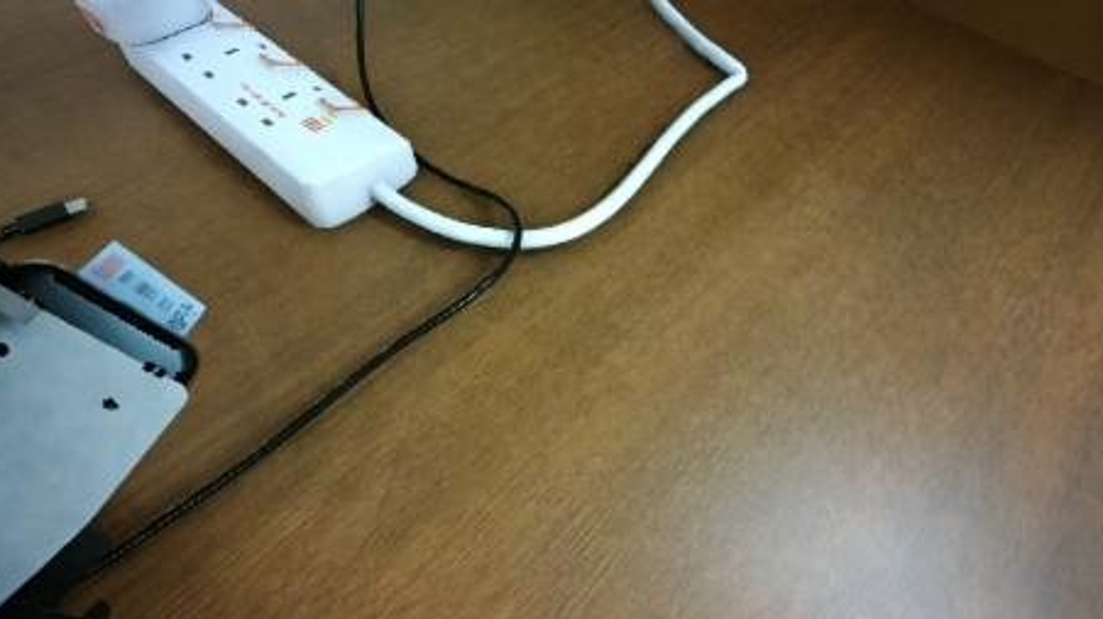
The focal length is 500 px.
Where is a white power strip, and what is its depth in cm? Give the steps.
Position in the image: (221, 62)
Edge pixels: (230, 153), (306, 66)
Size in the image = √((306 - 230)² + (153 - 66)²) = 116 px
Physical size ≈ 6.6 cm
Distance = focal length × physical size / size in the image = 500 × 6.6 / 116 = 28.4 cm
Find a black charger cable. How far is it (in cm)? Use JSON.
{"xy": [331, 397], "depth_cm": 19.0}
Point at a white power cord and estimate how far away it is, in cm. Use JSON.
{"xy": [725, 64], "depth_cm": 33.4}
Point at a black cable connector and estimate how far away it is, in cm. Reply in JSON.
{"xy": [50, 216], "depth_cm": 24.0}
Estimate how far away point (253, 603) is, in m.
0.17
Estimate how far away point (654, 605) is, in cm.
17.6
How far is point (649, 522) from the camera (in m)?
0.19
